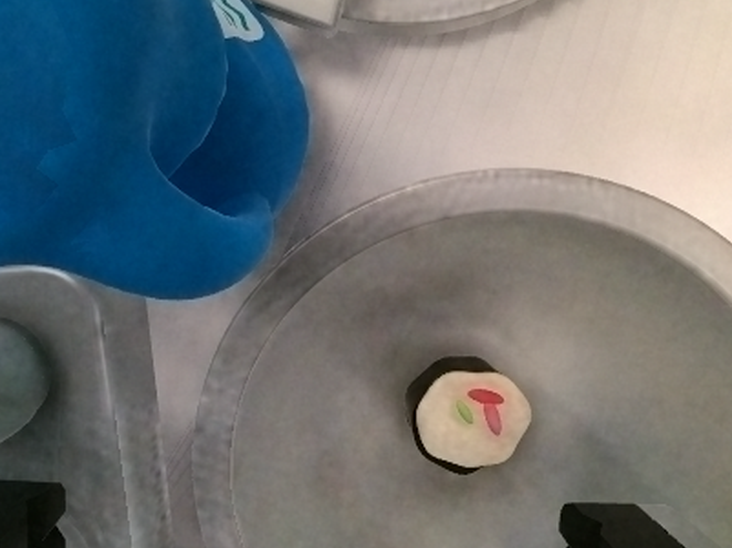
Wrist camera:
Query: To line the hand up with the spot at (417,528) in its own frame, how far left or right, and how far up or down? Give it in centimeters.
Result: 4 centimeters to the right, 6 centimeters down.
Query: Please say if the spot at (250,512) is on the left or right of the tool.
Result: Left.
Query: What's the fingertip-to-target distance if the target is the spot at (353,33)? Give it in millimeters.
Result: Around 104 millimeters.
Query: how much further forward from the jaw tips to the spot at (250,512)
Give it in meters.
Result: Around 0.06 meters.
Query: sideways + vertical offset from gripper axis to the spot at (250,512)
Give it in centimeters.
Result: 2 centimeters to the left, 4 centimeters down.
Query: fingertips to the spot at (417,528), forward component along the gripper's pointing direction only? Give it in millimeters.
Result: Around 99 millimeters.
